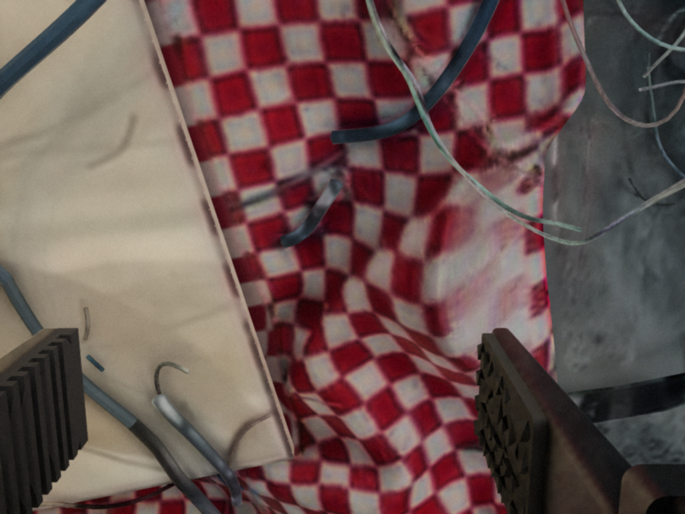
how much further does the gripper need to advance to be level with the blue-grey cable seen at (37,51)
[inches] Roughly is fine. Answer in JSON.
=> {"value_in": 2}
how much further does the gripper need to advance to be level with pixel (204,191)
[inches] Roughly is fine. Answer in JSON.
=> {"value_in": 4}
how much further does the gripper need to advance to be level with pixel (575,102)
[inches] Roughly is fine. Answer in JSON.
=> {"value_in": 5}
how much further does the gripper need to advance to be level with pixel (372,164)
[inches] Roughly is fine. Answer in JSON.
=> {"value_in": 5}
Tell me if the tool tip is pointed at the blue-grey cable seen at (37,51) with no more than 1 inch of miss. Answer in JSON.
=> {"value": false}
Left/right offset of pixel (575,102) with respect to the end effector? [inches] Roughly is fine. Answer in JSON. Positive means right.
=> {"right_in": 4}
